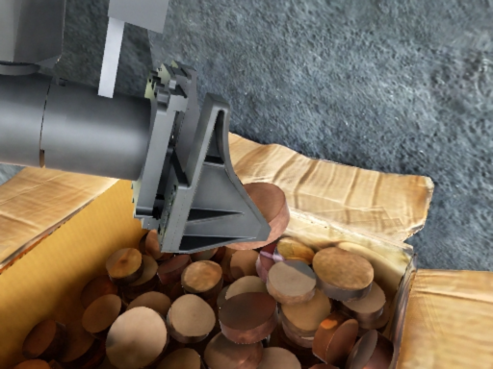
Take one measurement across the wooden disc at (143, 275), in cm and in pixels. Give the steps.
Physical span ≈ 5.5 cm
Opposite edges: (133, 293), (154, 260)
Span in the image = √((154 − 133)² + (293 − 260)²) = 39 px
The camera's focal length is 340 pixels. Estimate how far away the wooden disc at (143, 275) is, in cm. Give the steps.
Depth = focal length × physical span ÷ span in the image = 340 × 5.5 ÷ 39 = 47.9 cm
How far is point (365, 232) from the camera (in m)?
0.425
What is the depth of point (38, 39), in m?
0.166
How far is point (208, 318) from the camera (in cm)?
40.6
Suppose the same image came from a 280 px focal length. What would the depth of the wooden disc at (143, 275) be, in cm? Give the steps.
Depth = focal length × physical span ÷ span in the image = 280 × 5.5 ÷ 39 = 39.5 cm
